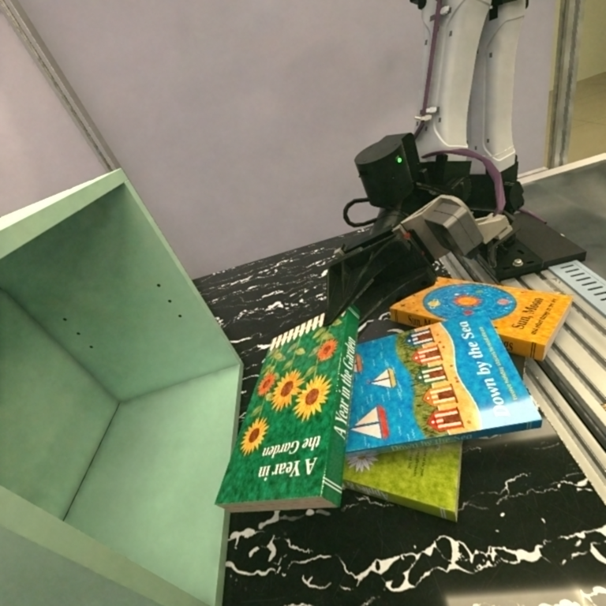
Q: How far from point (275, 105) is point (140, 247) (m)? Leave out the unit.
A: 0.525
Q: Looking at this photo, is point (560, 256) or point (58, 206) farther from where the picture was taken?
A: point (560, 256)
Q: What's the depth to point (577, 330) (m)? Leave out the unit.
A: 0.417
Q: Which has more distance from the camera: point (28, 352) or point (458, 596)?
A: point (28, 352)
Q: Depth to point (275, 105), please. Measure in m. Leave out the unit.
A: 0.755
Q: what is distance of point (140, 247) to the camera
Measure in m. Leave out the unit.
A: 0.433
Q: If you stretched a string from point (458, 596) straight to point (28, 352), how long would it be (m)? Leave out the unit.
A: 0.571
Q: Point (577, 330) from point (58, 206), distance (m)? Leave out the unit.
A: 0.589
